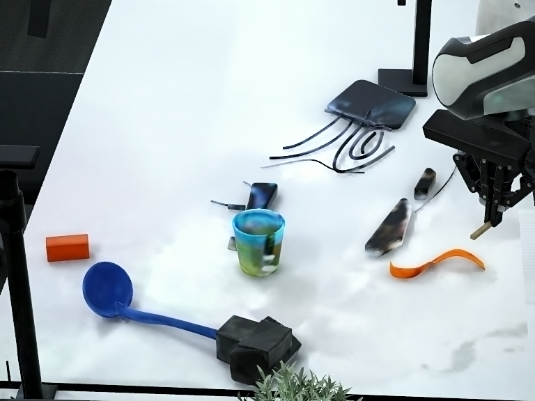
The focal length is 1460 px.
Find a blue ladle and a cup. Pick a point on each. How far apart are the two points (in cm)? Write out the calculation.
Blue ladle: at (114, 285), depth ~ 201.2 cm
Cup: at (260, 244), depth ~ 202.7 cm
Offset across the image ~ 20.8 cm
Depth offset = 202.7 - 201.2 = 1.5 cm
Total distance = sqrt(offset across the image**2 + depth offset**2) = sqrt(20.8**2 + 1.5**2) = 20.9 cm
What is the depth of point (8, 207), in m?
1.654
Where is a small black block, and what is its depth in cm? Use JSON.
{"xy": [419, 189], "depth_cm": 222.3}
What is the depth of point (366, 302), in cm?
201.5
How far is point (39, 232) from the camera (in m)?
2.169
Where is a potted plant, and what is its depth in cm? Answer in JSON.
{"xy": [286, 383], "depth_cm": 163.9}
